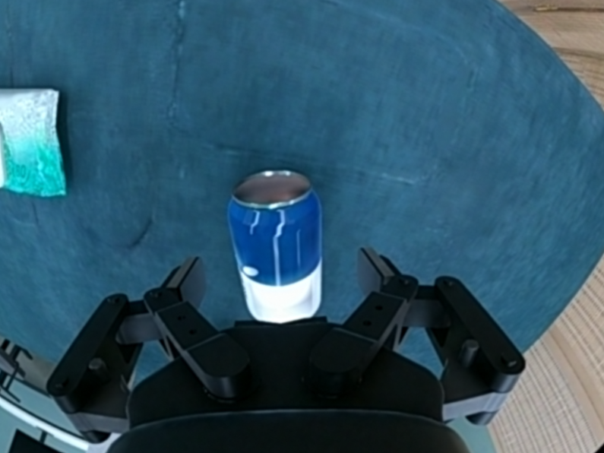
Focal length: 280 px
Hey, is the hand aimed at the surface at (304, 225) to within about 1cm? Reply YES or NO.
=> NO.
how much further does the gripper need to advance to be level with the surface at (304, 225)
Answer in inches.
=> Roughly 0.7in ahead of the tips.
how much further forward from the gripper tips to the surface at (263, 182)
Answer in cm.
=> 5.0cm from the fingertips.
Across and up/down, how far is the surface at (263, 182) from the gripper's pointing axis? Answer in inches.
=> It's 0.4in to the left and 1.5in up.
